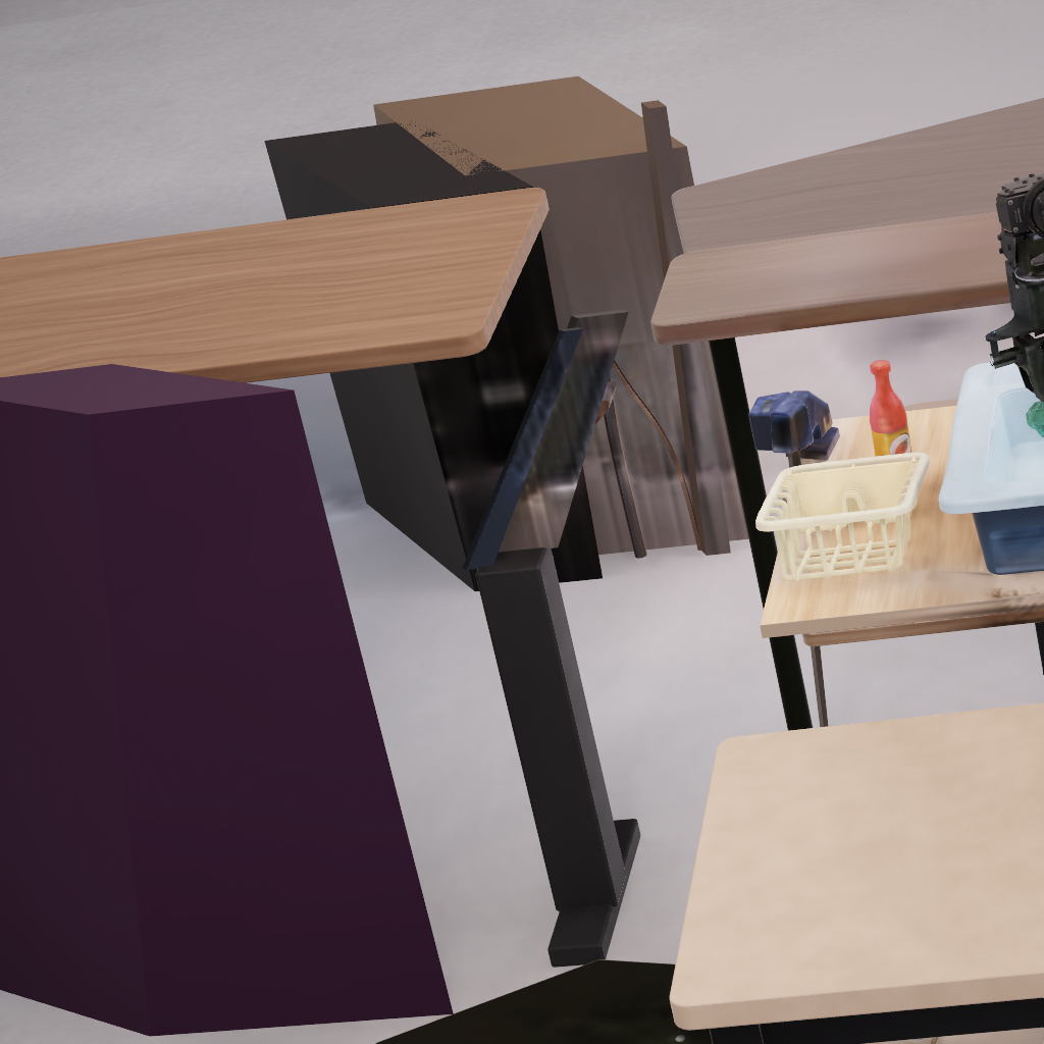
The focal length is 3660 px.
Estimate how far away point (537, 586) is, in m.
3.825
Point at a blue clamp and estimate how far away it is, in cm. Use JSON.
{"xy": [791, 420], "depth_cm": 322.3}
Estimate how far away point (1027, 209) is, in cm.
288.3
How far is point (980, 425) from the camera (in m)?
3.093
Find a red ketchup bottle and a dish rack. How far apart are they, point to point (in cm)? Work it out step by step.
Red ketchup bottle: pixel (883, 413), depth ~ 319.5 cm
Dish rack: pixel (820, 506), depth ~ 316.6 cm
Difference in the image plane ~ 9.9 cm
Depth difference = 319.5 - 316.6 = 2.9 cm
Distance = sqrt(difference in the image plane**2 + depth difference**2) = sqrt(9.9**2 + 2.9**2) = 10.3 cm
